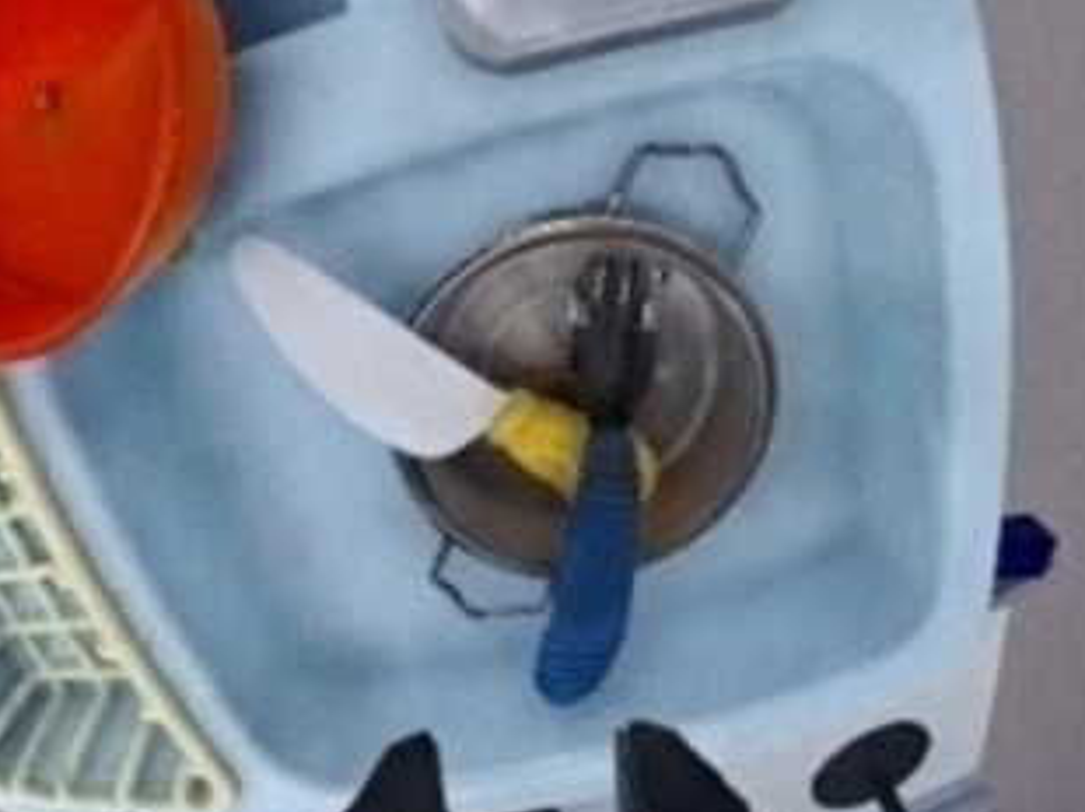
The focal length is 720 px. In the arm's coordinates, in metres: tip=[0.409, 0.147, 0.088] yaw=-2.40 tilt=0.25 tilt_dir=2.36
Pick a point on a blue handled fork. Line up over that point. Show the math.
Blue handled fork: pixel (610, 495)
Going straight down, the gripper lands at: (512, 570)
Gap right in the picture ≈ 0.024 m
Gap up in the picture ≈ 0.029 m
Picture right, in the arm's axes = (cos(yaw), sin(yaw)) = (cos(-2.40), sin(-2.40)) = (-0.737, -0.675)
Picture up, in the arm's axes = (-sin(yaw), cos(yaw)) = (0.675, -0.737)
Move = gap right * picture right + gap up * picture up = 0.024 * (-0.737, -0.675) + 0.029 * (0.675, -0.737) = (0.002, -0.038) m
Goal = tip + move = (0.409, 0.147) + (0.002, -0.038) = (0.411, 0.109) m
Length of the move = sqrt(0.002^2 + (-0.038)^2) = 0.038 m
Lined up already (within 0.02 m)? 0.038 >= 0.02, so no
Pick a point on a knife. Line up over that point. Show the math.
Knife: pixel (341, 365)
Going straight down, the gripper lands at: (512, 570)
Gap right in the picture ≈ -0.040 m
Gap up in the picture ≈ 0.064 m
Picture right, in the arm's axes = (cos(yaw), sin(yaw)) = (cos(-2.40), sin(-2.40)) = (-0.737, -0.675)
Picture up, in the arm's axes = (-sin(yaw), cos(yaw)) = (0.675, -0.737)
Move = gap right * picture right + gap up * picture up = -0.040 * (-0.737, -0.675) + 0.064 * (0.675, -0.737) = (0.073, -0.020) m
Goal = tip + move = (0.409, 0.147) + (0.073, -0.020) = (0.482, 0.127) m
Length of the move = sqrt(0.073^2 + (-0.020)^2) = 0.076 m
Lined up already (within 0.02 m)? 0.076 >= 0.02, so no
